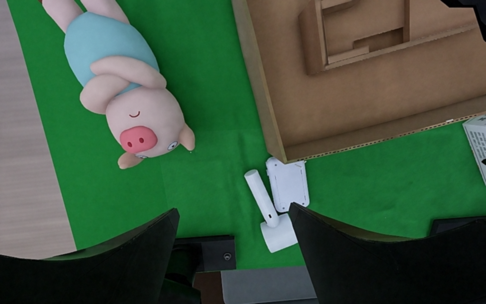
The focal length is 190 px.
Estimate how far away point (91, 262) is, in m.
0.06
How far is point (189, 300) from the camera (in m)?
0.25
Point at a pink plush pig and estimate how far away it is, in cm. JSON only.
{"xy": [98, 49], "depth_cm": 19.6}
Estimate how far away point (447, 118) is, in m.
0.27
